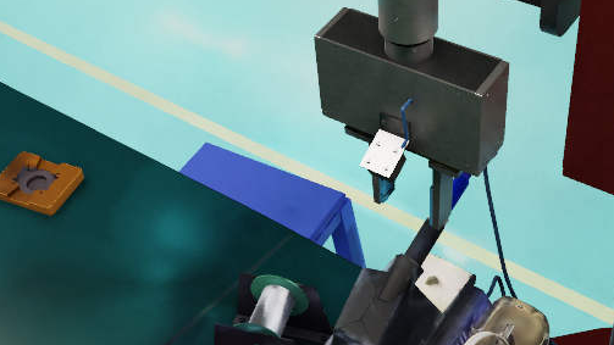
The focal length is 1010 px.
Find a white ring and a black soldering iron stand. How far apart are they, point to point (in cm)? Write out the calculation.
White ring: at (473, 339), depth ≈ 93.2 cm
Black soldering iron stand: at (388, 302), depth ≈ 89.6 cm
Offset in the image plane ≈ 9.0 cm
Depth offset = 93.2 - 89.6 = 3.6 cm
Distance = sqrt(offset in the image plane^2 + depth offset^2) = sqrt(9.0^2 + 3.6^2) = 9.7 cm
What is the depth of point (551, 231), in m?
2.090
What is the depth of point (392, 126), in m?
0.784
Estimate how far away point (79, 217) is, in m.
1.233
